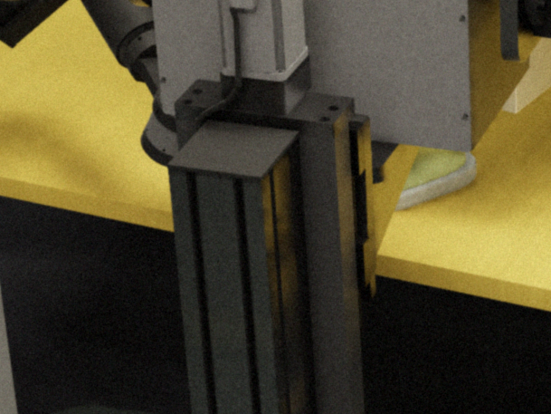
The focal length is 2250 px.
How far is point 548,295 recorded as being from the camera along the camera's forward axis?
2160 millimetres

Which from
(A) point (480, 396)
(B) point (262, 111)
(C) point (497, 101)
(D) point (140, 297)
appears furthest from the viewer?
(D) point (140, 297)

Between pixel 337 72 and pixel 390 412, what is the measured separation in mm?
1454

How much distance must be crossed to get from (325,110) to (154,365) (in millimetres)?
1688

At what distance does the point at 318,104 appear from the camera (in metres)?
1.815

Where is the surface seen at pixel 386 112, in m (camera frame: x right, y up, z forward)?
(0.094, 0.079, 1.904)

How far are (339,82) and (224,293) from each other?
0.224 m

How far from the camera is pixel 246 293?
180.9cm

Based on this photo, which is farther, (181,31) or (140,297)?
(140,297)

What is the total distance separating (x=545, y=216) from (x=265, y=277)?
1.884 ft

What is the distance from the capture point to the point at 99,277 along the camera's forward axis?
3.625m

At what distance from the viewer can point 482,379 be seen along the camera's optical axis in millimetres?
3334

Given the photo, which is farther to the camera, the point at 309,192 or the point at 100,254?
the point at 100,254

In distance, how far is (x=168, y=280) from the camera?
3585mm

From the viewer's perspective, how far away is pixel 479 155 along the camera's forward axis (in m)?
2.404

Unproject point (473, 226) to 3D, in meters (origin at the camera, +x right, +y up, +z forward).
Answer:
(0.199, -0.019, 2.272)

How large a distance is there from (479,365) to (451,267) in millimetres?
1174

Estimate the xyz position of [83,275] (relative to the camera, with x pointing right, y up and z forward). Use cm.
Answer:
(-31.0, -11.1, 363.2)

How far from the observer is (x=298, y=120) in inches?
70.66

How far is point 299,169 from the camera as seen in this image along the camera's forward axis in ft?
5.945

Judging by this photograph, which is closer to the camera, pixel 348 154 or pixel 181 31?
pixel 348 154

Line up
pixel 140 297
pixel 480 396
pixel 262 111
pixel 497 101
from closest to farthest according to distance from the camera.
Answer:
pixel 262 111 → pixel 497 101 → pixel 480 396 → pixel 140 297

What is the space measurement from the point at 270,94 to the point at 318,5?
0.394ft
